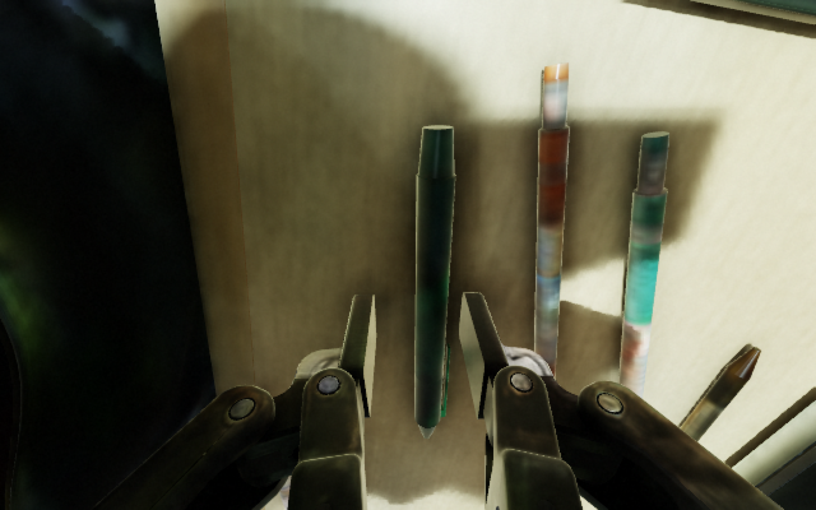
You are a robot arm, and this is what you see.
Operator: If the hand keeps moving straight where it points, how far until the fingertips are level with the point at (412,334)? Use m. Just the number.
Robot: 0.006
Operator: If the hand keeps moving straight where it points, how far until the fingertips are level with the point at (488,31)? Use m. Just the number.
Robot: 0.006
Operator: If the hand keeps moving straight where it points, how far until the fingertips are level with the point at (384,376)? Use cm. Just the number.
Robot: 0.6
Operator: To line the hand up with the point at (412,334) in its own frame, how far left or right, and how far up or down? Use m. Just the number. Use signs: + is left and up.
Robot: 0.003, -0.017
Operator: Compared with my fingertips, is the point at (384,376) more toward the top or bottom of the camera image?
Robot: bottom
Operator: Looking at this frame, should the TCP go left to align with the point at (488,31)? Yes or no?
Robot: no
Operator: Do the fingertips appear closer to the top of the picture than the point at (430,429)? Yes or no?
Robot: yes
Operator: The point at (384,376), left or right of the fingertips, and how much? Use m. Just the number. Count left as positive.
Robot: 0.015
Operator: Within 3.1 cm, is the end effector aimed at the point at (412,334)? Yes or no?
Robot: yes
